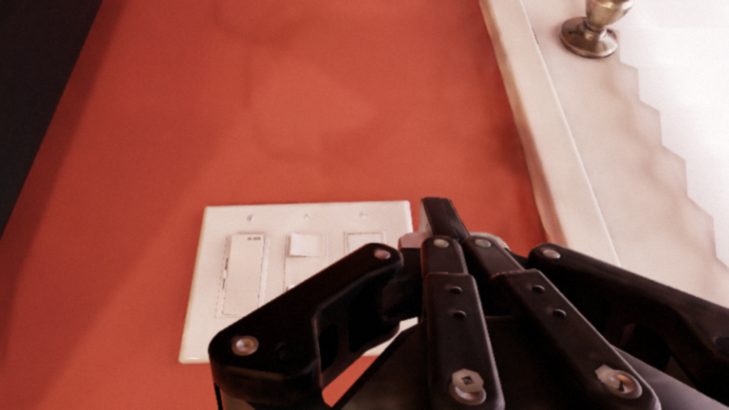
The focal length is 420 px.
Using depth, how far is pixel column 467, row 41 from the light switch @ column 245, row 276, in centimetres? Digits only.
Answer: 35.0
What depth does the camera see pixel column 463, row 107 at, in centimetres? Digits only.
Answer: 41.9
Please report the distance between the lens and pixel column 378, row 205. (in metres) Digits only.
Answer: 0.349
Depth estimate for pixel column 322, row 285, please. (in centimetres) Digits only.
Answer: 10.5
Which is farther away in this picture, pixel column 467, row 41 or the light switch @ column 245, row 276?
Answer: pixel column 467, row 41
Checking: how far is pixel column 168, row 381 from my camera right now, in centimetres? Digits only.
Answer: 28.5
